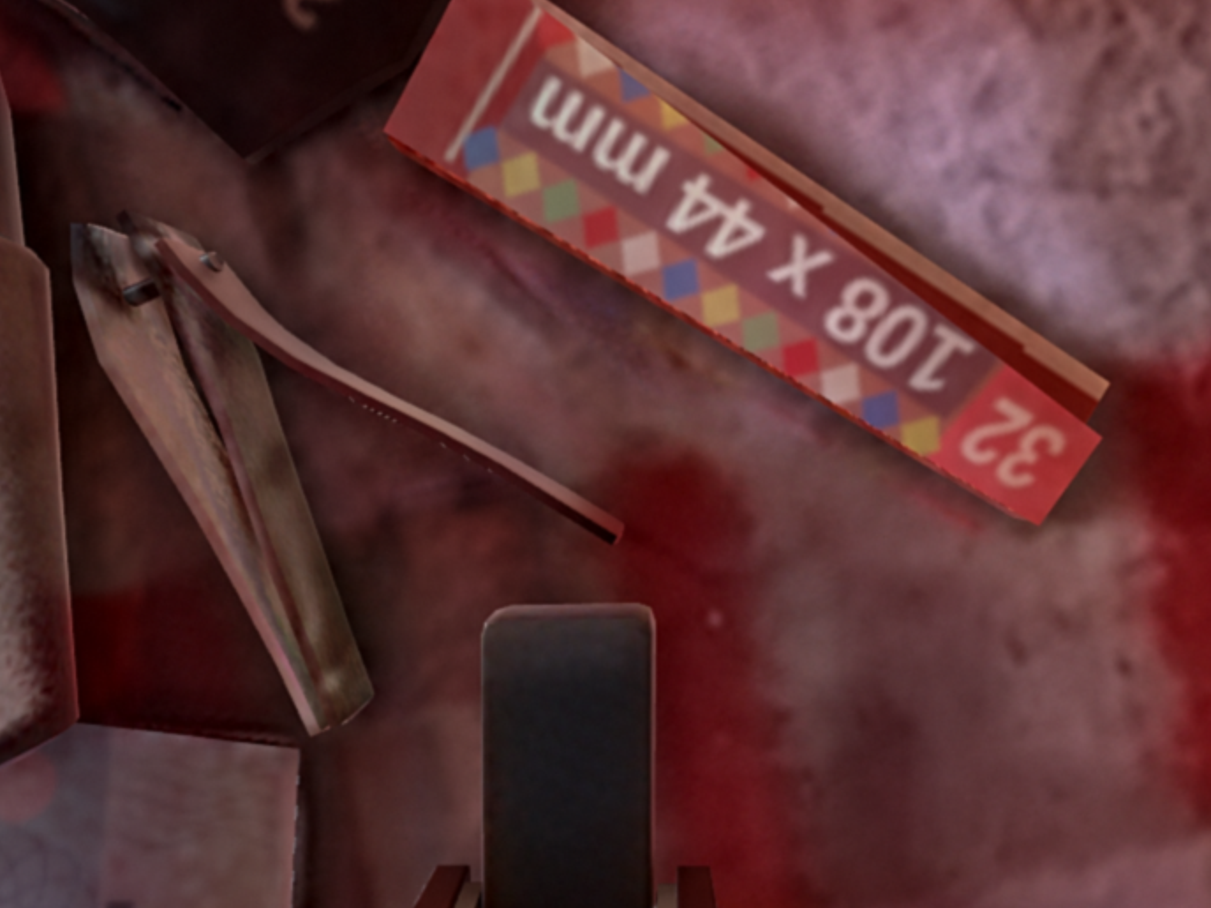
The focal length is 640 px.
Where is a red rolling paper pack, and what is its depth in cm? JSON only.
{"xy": [637, 163], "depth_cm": 8.7}
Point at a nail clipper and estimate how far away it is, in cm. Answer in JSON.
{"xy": [312, 642], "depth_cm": 8.4}
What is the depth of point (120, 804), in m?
0.09
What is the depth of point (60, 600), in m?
0.09
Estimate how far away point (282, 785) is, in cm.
9.2
